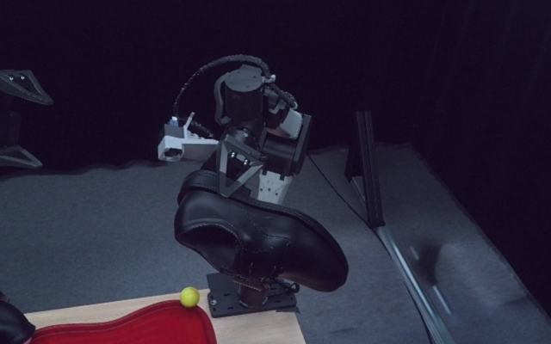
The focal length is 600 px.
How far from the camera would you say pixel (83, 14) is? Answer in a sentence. Its depth is about 239 centimetres.
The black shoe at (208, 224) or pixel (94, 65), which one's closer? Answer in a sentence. I'd say the black shoe at (208, 224).
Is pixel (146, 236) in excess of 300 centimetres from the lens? no
